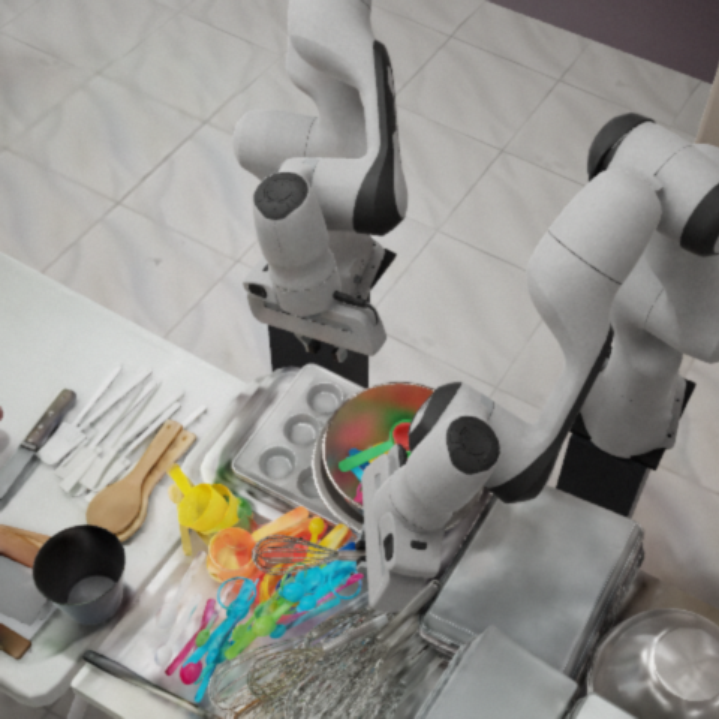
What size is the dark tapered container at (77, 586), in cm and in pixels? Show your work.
Physical span ≈ 14.1 cm
Opposite edges: (51, 537), (119, 605)
Span in pixels = √((119 - 51)² + (605 - 537)²) = 96 px
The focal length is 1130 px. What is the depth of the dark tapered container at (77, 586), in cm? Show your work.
Distance from the camera = focal length × physical span / span in pixels = 1130 × 14.1 / 96 = 166.0 cm
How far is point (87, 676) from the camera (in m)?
1.607
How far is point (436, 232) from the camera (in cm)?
321.3
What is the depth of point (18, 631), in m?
1.633
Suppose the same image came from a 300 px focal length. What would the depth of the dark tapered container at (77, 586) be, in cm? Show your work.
Distance from the camera = focal length × physical span / span in pixels = 300 × 14.1 / 96 = 44.1 cm
